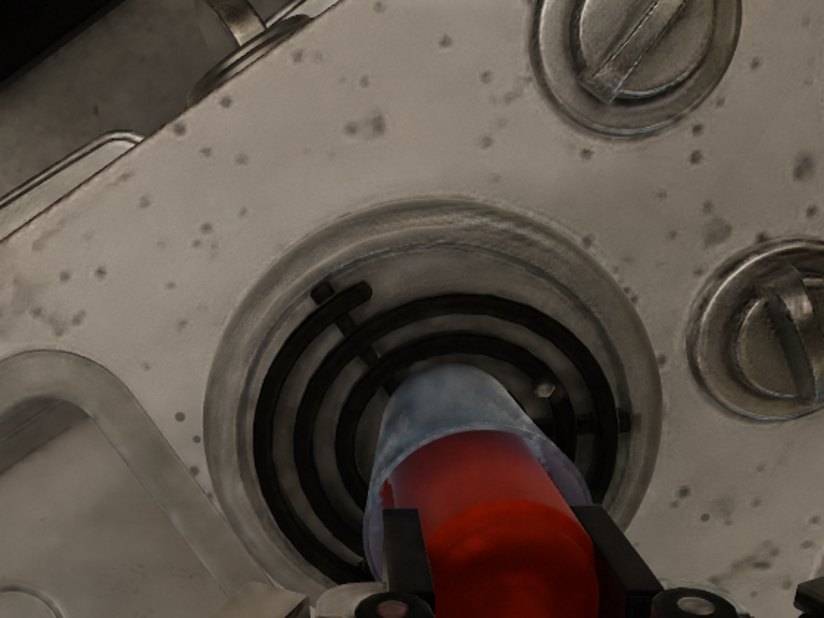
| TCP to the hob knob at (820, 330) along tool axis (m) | 0.07 |
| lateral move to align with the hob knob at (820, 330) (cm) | right by 10 |
